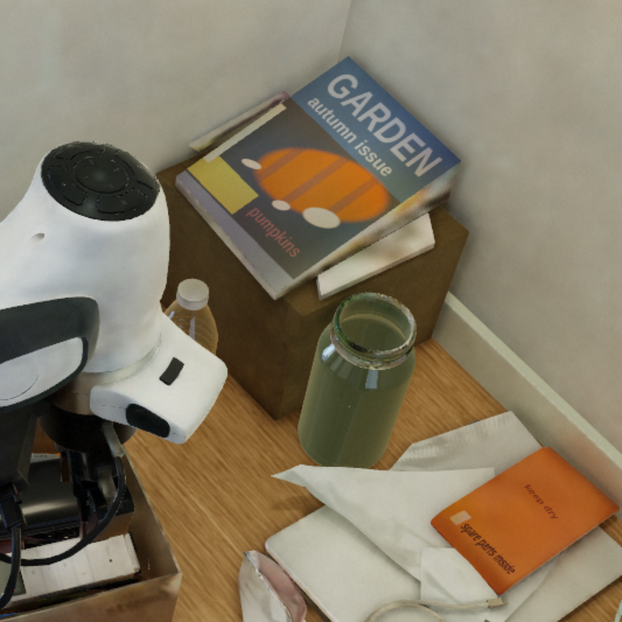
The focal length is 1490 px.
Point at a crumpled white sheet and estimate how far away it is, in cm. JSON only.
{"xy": [399, 524], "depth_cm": 138.9}
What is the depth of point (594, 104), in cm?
125.8
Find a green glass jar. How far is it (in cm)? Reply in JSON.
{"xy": [377, 353], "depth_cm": 131.4}
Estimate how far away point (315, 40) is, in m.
1.464
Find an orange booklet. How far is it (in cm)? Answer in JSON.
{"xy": [554, 496], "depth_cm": 142.1}
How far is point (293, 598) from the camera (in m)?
1.314
